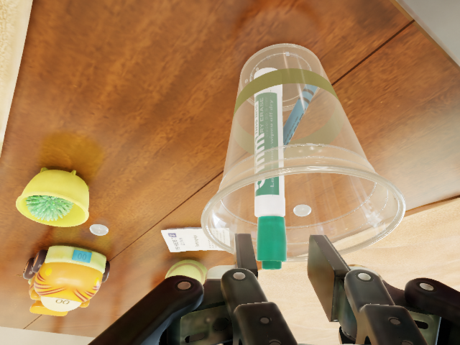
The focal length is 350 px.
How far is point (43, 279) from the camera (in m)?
0.42
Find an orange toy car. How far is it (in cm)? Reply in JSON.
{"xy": [53, 280], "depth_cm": 42.4}
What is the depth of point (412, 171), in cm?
32.4
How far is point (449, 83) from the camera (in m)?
0.24
